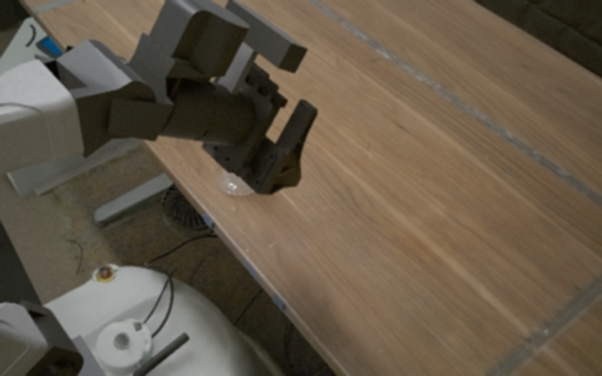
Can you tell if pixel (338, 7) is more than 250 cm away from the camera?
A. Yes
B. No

B. No

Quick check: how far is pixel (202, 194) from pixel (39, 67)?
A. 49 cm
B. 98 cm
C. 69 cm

A. 49 cm

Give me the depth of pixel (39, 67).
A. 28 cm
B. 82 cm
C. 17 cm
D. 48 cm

D. 48 cm

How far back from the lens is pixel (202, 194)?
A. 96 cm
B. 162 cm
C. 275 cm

A. 96 cm

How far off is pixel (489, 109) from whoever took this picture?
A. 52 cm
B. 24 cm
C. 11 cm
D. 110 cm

D. 110 cm

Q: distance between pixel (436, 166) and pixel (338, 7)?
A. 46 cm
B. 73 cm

A. 46 cm

